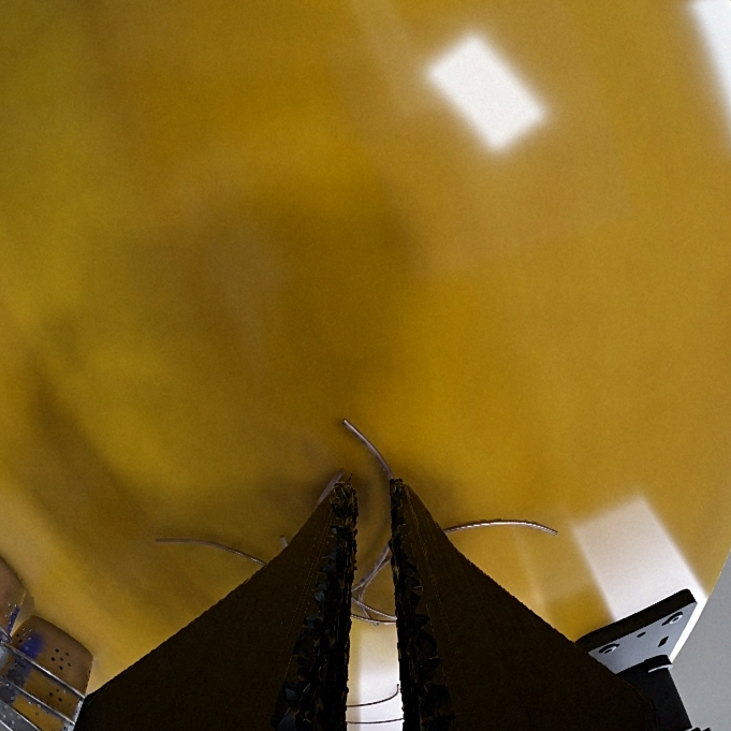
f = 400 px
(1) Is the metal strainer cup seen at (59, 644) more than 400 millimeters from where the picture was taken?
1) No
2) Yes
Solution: 1) No
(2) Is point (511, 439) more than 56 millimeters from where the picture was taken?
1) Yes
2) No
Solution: 1) Yes
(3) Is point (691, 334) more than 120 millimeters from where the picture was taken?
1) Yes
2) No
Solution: 2) No
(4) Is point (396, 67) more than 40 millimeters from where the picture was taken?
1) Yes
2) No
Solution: 1) Yes
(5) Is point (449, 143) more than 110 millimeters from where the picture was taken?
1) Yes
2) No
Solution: 2) No
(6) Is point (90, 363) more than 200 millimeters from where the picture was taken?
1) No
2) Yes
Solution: 1) No
